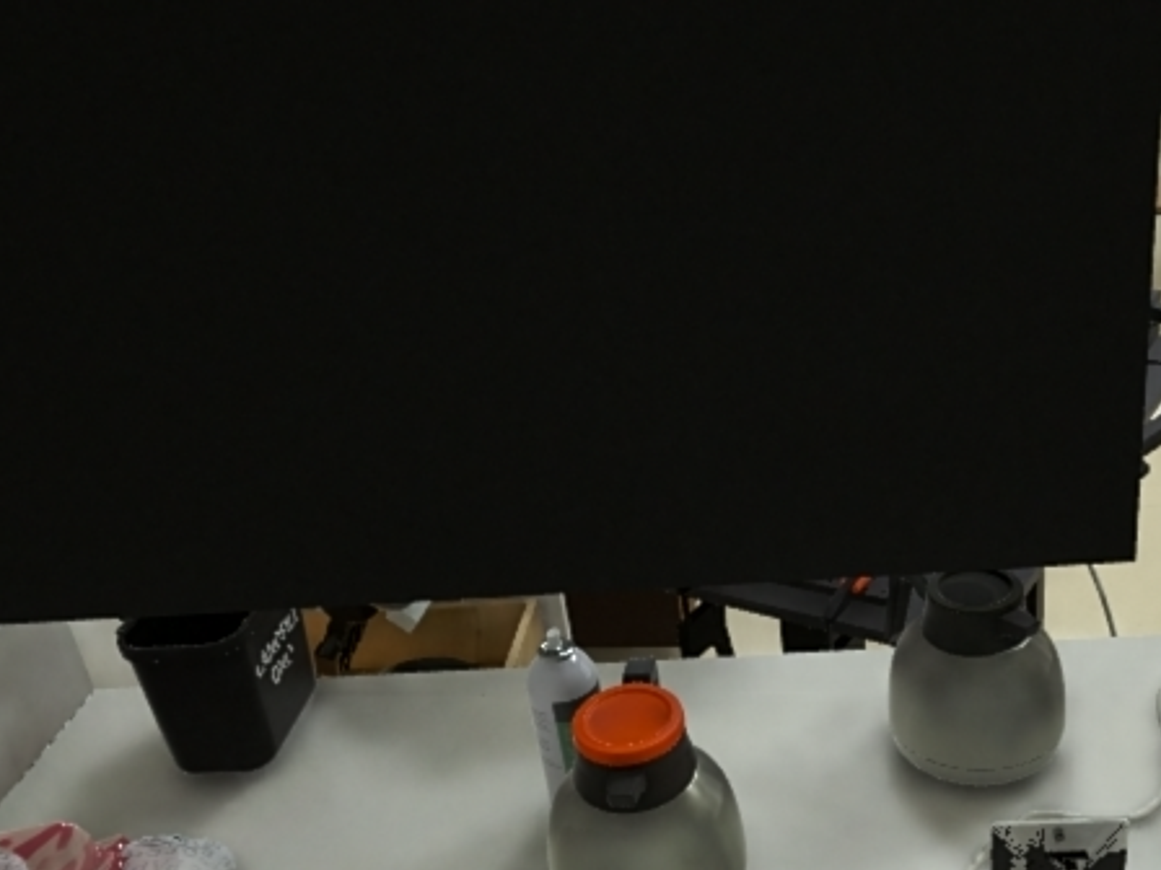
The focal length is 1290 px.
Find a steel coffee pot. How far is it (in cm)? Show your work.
Pixel: (677, 827)
Endpoints: (549, 864), (743, 823)
Apparent span = sqrt((743 - 549)^2 + (864 - 823)^2) = 198 px
Real span: about 16.1 cm
Depth = focal length * real span / apparent span = 1290 * 16.1 / 198 = 104.9 cm
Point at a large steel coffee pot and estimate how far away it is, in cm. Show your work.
Pixel: (980, 677)
Endpoints: (888, 679), (1064, 679)
Apparent span = 1064 - 888 = 176 px
Real span: about 16.2 cm
Depth = focal length * real span / apparent span = 1290 * 16.2 / 176 = 118.7 cm
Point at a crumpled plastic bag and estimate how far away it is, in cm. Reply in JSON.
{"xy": [68, 863], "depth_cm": 109.7}
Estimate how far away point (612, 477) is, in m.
0.613
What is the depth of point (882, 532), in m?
0.622
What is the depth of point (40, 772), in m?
1.343
